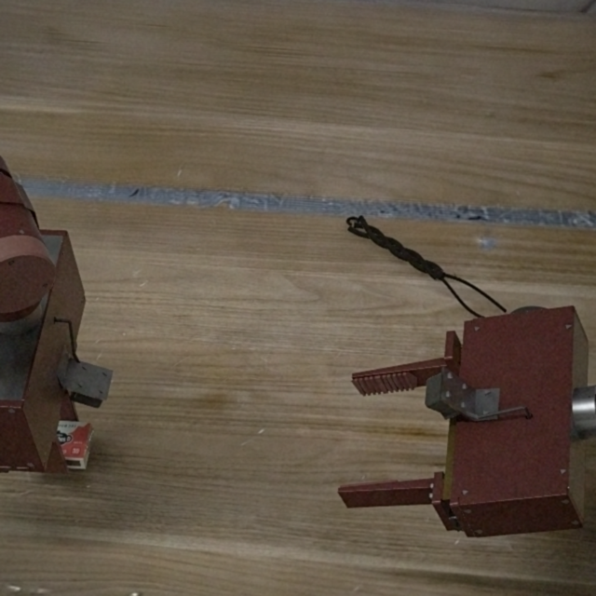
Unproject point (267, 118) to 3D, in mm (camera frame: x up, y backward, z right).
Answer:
(167, -1742, -28)

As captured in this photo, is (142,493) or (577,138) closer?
(142,493)

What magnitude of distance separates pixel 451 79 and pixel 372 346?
32.5 centimetres

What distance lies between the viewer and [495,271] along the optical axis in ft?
5.33

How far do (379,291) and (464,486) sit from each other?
1.189 ft

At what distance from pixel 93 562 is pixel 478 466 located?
339 mm

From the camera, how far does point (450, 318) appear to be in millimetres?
1594

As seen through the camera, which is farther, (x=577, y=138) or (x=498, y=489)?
(x=577, y=138)

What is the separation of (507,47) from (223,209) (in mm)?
335

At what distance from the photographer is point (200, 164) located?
1707 millimetres

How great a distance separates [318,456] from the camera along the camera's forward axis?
150.9cm

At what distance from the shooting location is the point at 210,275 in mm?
1627

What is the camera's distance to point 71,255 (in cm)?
140.1

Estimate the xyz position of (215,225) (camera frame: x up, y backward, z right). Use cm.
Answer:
(6.4, -166.2, -7.3)

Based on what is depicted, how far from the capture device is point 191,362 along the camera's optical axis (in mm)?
1569

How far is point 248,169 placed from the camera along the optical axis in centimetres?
170.2

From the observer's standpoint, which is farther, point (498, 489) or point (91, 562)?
point (91, 562)
